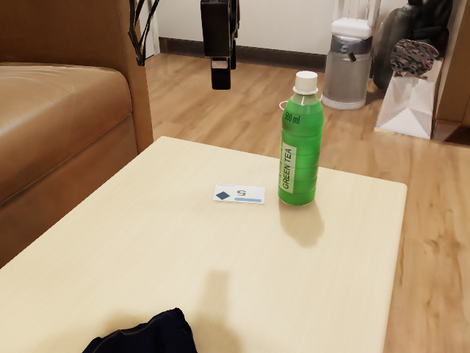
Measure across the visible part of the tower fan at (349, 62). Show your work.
True span ≈ 41.6 cm
Edge pixels: (343, 110), (355, 18)
Apparent span = √((355 − 343)² + (110 − 18)²) = 93 px
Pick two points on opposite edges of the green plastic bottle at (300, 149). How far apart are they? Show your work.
True span ≈ 6.0 cm
Edge pixels: (280, 148), (320, 151)
Apparent span = √((320 − 280)² + (151 − 148)²) = 40 px
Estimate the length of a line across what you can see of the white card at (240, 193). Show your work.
True span ≈ 8.5 cm
Edge pixels: (214, 192), (264, 195)
Apparent span = √((264 − 214)² + (195 − 192)²) = 50 px
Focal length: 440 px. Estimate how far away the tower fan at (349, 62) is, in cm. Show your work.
Distance = focal length × true span / apparent span = 440 × 41.6 / 93 = 196.8 cm
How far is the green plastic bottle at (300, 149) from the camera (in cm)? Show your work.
Distance = focal length × true span / apparent span = 440 × 6.0 / 40 = 66.0 cm
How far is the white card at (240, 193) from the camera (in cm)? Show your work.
Distance = focal length × true span / apparent span = 440 × 8.5 / 50 = 74.8 cm
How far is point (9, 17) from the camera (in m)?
1.344
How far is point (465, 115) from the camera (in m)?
1.732
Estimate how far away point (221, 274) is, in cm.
58.2
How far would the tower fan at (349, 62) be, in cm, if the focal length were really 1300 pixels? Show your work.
Distance = focal length × true span / apparent span = 1300 × 41.6 / 93 = 581.5 cm
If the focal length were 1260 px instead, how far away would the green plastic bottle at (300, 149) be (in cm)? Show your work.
Distance = focal length × true span / apparent span = 1260 × 6.0 / 40 = 189.0 cm
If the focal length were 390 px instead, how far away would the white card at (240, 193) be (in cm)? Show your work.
Distance = focal length × true span / apparent span = 390 × 8.5 / 50 = 66.3 cm
